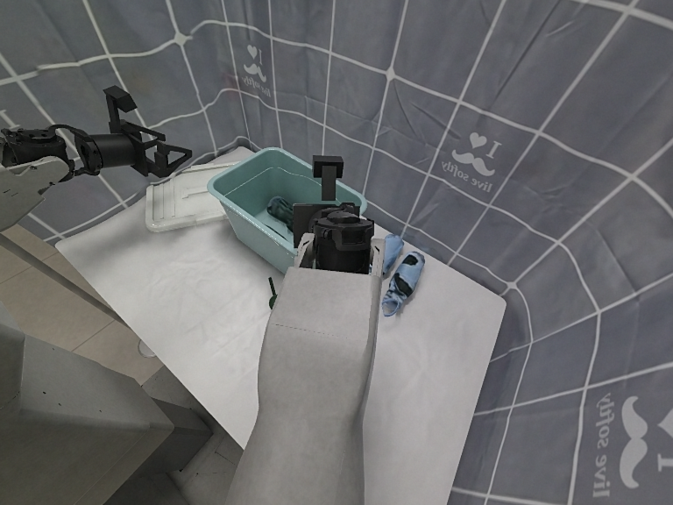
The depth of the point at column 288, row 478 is 17.0 cm.
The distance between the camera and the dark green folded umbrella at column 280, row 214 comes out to 73.3 cm.
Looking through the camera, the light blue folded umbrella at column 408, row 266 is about 65.9 cm away.
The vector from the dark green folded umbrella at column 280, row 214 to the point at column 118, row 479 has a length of 62.5 cm.
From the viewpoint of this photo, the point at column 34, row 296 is 131.9 cm away.
